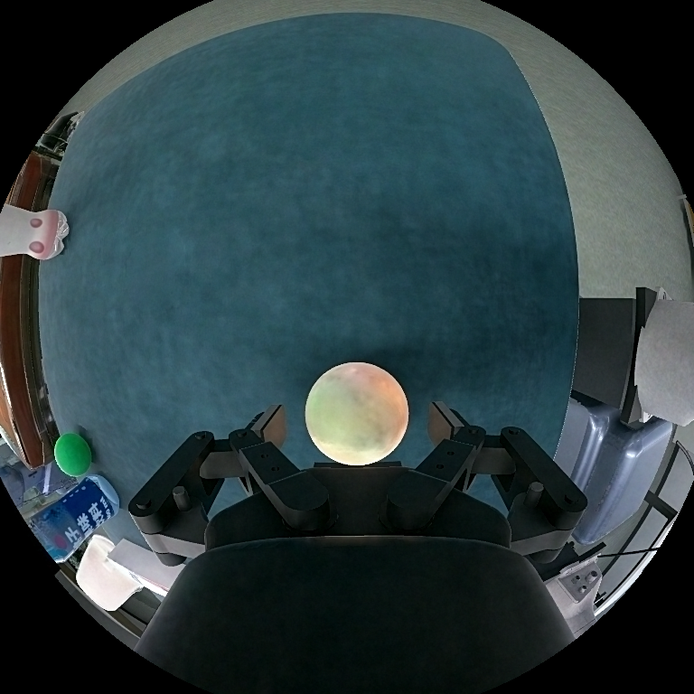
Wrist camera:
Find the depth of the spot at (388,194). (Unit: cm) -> 16 cm
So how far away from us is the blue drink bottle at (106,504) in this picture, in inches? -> 7 in
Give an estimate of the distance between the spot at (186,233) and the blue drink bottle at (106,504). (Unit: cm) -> 37 cm
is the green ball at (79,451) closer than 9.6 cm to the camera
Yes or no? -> No
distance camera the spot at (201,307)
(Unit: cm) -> 18 cm
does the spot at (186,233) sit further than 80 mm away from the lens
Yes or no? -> Yes
